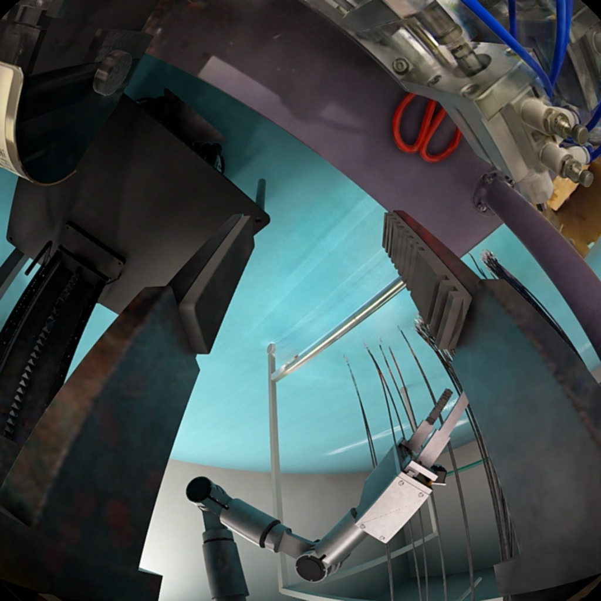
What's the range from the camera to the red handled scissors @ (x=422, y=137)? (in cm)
Roughly 21.6 cm

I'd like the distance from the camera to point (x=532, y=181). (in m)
Roughly 0.115 m

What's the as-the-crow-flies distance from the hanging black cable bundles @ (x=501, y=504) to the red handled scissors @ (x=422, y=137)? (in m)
Roughly 0.581 m

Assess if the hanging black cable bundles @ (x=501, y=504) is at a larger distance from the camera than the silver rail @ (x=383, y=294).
No

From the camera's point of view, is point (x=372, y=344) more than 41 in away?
Yes

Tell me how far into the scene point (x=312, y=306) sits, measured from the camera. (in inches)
Roughly 47.1 in

